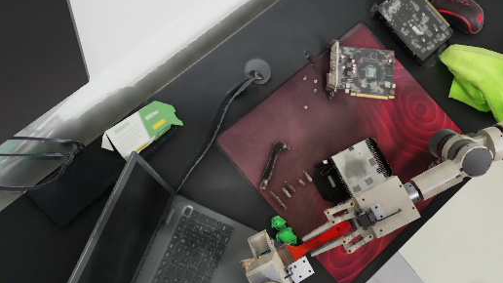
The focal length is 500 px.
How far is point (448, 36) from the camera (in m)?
1.12
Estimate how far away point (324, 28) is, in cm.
112.1
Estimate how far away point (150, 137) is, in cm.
96.1
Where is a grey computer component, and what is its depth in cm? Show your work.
Position in the image: (362, 68)
Opposite edges: (360, 48), (360, 96)
Apparent span = 96 - 48 = 48 px
Real span ≈ 11.1 cm
Distance = focal length * real span / apparent span = 500 * 11.1 / 48 = 115.6 cm
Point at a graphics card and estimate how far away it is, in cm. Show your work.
Position in the image: (414, 28)
Opposite edges: (394, 41), (436, 10)
Apparent span = sqrt((436 - 394)^2 + (41 - 10)^2) = 52 px
Real span ≈ 11.5 cm
Distance = focal length * real span / apparent span = 500 * 11.5 / 52 = 110.6 cm
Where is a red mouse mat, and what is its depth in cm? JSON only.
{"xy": [408, 129], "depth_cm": 109.7}
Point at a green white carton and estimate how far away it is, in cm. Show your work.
Position in the image: (144, 124)
Opposite edges: (109, 150), (174, 108)
Apparent span = sqrt((174 - 109)^2 + (150 - 108)^2) = 77 px
Real span ≈ 15.3 cm
Distance = focal length * real span / apparent span = 500 * 15.3 / 77 = 99.4 cm
